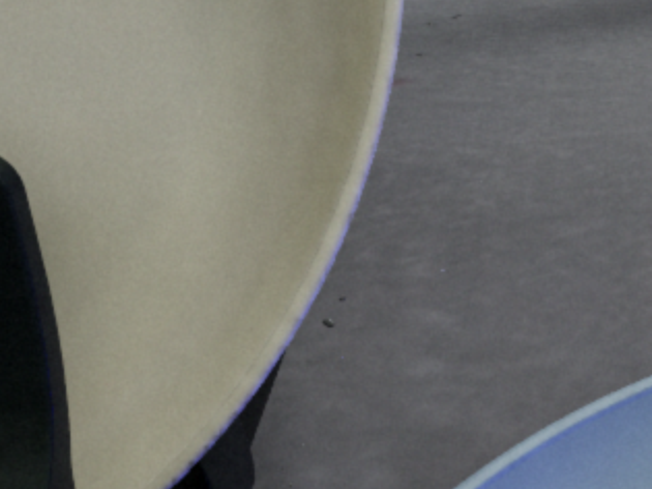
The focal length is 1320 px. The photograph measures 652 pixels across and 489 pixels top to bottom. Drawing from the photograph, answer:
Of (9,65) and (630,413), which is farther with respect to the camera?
(9,65)

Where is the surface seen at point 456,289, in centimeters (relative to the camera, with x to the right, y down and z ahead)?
(2.9, 1.0, 28.9)

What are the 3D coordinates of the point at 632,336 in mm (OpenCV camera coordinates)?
(59, 18, 254)

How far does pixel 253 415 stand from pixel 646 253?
0.102m

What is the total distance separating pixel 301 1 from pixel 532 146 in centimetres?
19.1

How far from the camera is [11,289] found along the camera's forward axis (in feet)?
0.526

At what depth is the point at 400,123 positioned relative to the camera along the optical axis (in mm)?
414

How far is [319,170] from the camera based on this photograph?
0.184 m

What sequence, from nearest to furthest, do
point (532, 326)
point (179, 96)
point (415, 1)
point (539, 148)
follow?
point (179, 96) → point (532, 326) → point (539, 148) → point (415, 1)

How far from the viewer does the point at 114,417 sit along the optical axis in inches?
7.68

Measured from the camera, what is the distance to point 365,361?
0.264m

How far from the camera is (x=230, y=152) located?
0.196 m

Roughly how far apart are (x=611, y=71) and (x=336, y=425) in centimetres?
23.1

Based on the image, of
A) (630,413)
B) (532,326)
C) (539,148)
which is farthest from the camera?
(539,148)

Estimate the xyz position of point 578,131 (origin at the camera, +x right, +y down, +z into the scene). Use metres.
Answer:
(0.073, -0.033, 0.379)

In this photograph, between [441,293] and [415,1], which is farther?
[415,1]

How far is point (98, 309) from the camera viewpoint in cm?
20.1

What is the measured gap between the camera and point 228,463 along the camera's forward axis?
213 millimetres

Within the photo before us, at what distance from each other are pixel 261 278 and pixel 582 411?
0.048m

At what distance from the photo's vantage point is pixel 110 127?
201mm

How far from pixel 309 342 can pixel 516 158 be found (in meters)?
0.114

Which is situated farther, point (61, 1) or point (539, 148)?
point (539, 148)
